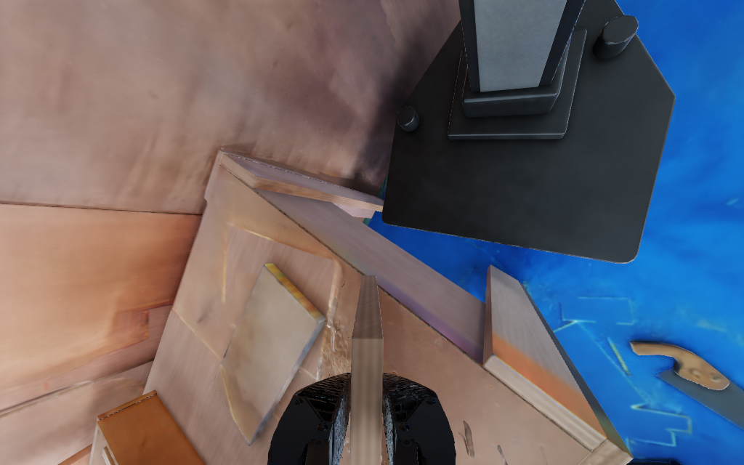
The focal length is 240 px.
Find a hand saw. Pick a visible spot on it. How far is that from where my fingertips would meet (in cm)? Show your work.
Where the fingertips would meet: at (366, 379), depth ≈ 16.9 cm
Hand saw: at (691, 375), depth ≈ 62.9 cm
Forward = object depth - fingertip depth = 62.9 - 16.9 = 46.0 cm
Right of the fingertips ≈ 85.8 cm
Down from the fingertips ≈ 27.6 cm
Total distance = sqrt(forward^2 + right^2 + down^2) = sqrt(46.0^2 + 85.8^2 + 27.6^2) = 101.2 cm
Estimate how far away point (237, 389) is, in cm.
38.7
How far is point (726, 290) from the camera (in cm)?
61.5
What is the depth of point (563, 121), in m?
0.50
